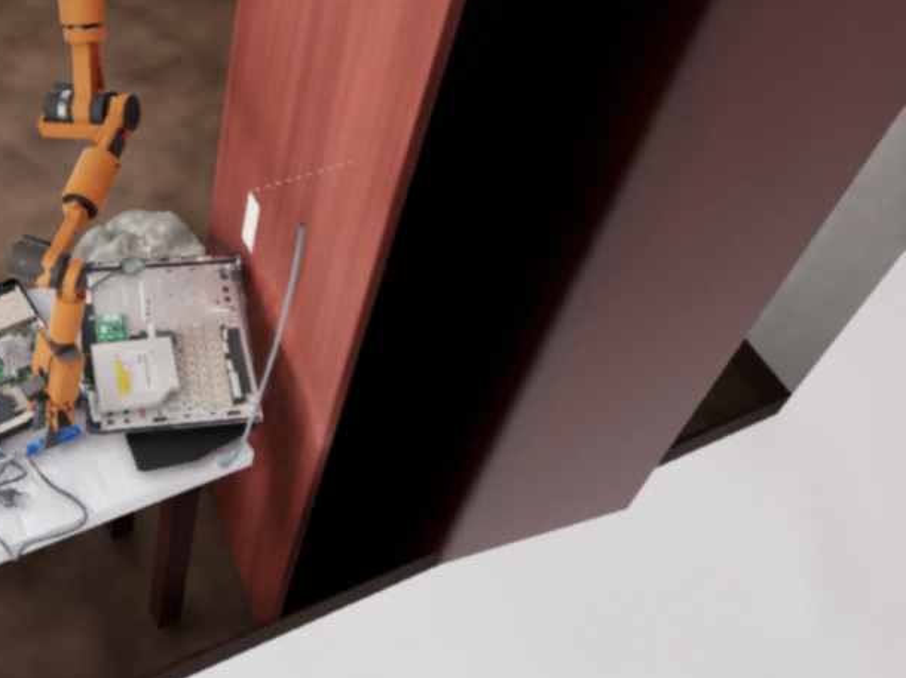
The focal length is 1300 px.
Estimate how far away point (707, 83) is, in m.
1.77
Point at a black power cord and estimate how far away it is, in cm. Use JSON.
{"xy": [8, 496], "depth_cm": 196.5}
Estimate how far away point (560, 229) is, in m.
1.93
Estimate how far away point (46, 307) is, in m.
2.21
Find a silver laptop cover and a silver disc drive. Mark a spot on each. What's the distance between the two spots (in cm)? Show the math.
Silver laptop cover: pixel (211, 384), depth ≈ 207.6 cm
Silver disc drive: pixel (125, 386), depth ≈ 203.7 cm
Difference across the image ≈ 13.2 cm
Depth difference = 207.6 − 203.7 = 3.9 cm
Distance = √(difference across the image² + depth difference²) = √(13.2² + 3.9²) = 13.8 cm
